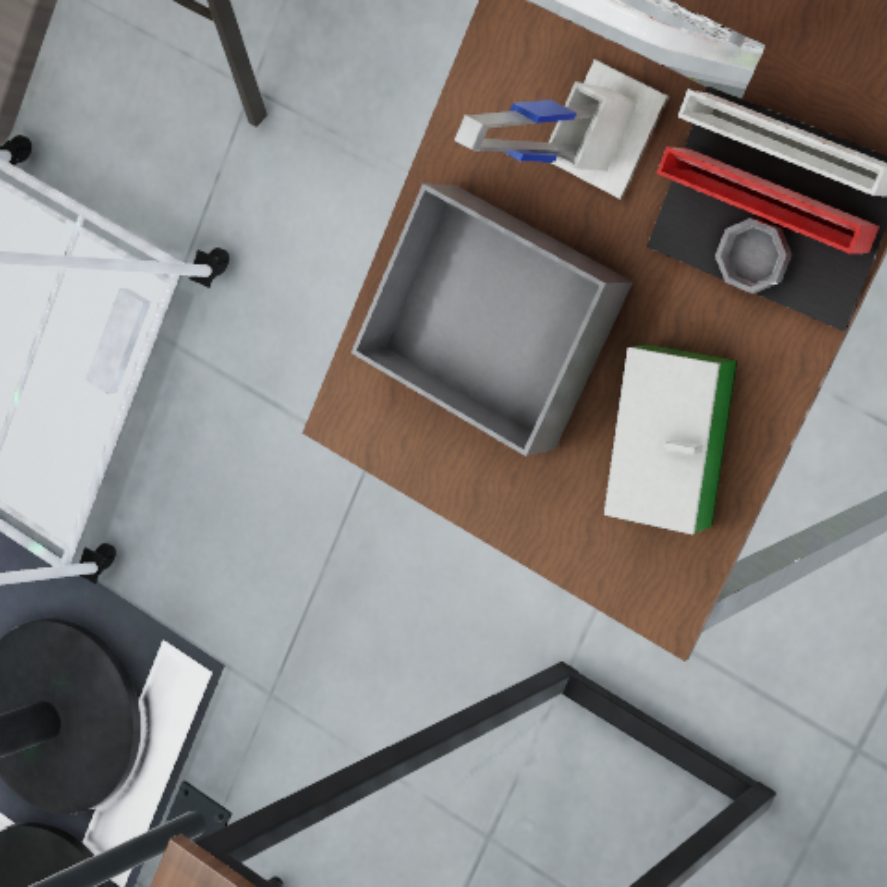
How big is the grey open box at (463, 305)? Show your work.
Real span: about 19.1 cm
Edge pixels: (388, 264), (589, 374)
Apparent span = sqrt((589 - 388)^2 + (374 - 264)^2) = 229 px
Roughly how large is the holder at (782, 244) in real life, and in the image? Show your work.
Real span: about 18.0 cm
Edge pixels: (661, 160), (879, 249)
Apparent span = sqrt((879 - 661)^2 + (249 - 160)^2) = 235 px
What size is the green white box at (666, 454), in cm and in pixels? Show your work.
Real span: about 14.0 cm
Edge pixels: (656, 526), (683, 351)
Apparent span = sqrt((683 - 656)^2 + (526 - 351)^2) = 177 px
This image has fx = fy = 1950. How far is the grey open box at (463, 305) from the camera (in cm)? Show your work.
Distance from the camera = focal length * real span / apparent span = 1950 * 19.1 / 229 = 162.6 cm
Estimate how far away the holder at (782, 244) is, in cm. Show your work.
Distance from the camera = focal length * real span / apparent span = 1950 * 18.0 / 235 = 149.4 cm
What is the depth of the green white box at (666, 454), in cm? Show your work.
Distance from the camera = focal length * real span / apparent span = 1950 * 14.0 / 177 = 154.2 cm
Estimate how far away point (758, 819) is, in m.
2.55
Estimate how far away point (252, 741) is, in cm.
286.8
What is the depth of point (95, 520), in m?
2.95
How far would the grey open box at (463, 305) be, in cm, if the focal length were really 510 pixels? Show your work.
Distance from the camera = focal length * real span / apparent span = 510 * 19.1 / 229 = 42.5 cm
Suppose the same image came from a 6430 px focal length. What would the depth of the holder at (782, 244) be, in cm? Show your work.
Distance from the camera = focal length * real span / apparent span = 6430 * 18.0 / 235 = 492.5 cm
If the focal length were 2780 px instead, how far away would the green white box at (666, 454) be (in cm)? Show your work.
Distance from the camera = focal length * real span / apparent span = 2780 * 14.0 / 177 = 219.9 cm
